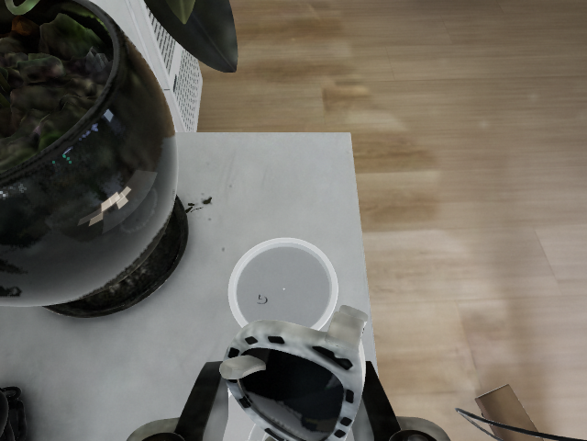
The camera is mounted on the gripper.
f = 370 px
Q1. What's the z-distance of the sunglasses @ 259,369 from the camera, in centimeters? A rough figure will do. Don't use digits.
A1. eleven centimetres

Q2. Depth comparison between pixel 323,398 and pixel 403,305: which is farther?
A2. pixel 403,305

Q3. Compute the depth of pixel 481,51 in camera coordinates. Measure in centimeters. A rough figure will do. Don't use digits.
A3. one hundred sixty centimetres

